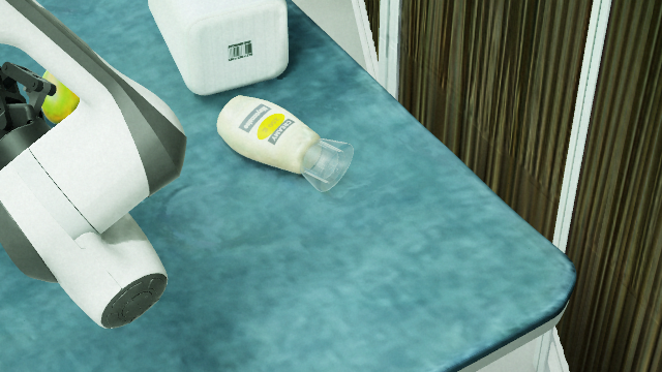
camera proximity the point at (558, 204) vs the cream mayonnaise bottle located at (265, 135): The cream mayonnaise bottle located at (265, 135)
3D dist the point at (191, 18) to the cream mayonnaise bottle located at (265, 135): 0.16m
measured depth of the point at (399, 154): 1.67m
depth reading for the point at (191, 18): 1.65m
farther from lens, the point at (298, 31) or the point at (49, 298): The point at (298, 31)
the point at (184, 29) camera distance: 1.65m
